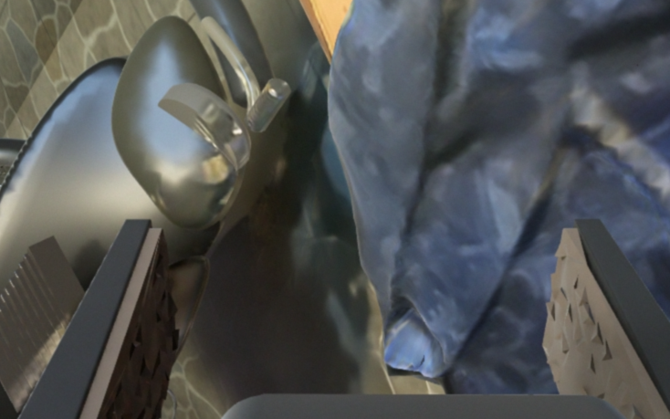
The z-distance from the camera to the surface at x=387, y=185 is 0.250 metres.
The distance between the lens and the surface at x=47, y=138 is 0.807 metres.
Of the surface at x=512, y=386 and the surface at x=504, y=53, the one nearer the lens is the surface at x=504, y=53.
Of the surface at x=193, y=299 and the surface at x=392, y=352, the one nearer the lens is the surface at x=392, y=352.
The z-distance from the camera to the surface at x=599, y=178 is 0.215 metres.
